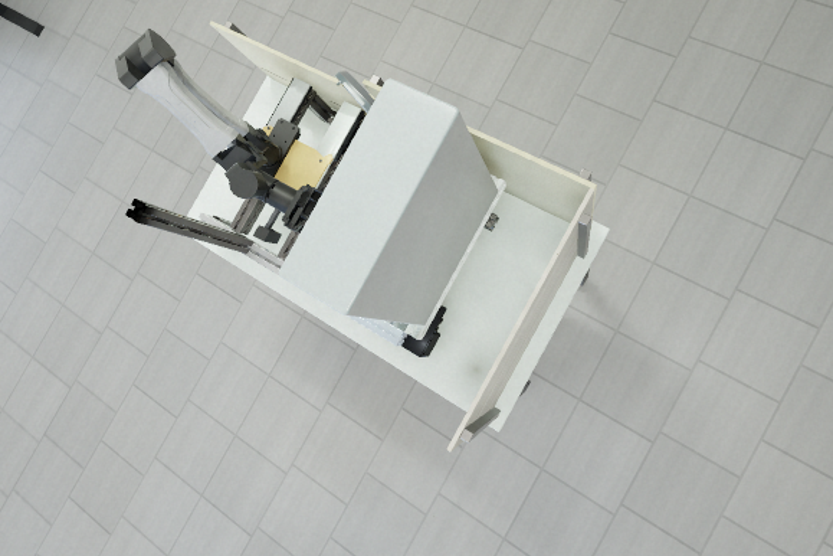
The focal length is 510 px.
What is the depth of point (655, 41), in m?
2.13
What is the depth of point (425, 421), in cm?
209.4
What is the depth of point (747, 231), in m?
1.93
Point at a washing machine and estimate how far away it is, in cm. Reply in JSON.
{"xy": [407, 245], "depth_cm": 89.0}
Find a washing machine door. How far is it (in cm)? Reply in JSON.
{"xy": [363, 95], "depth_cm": 101.3}
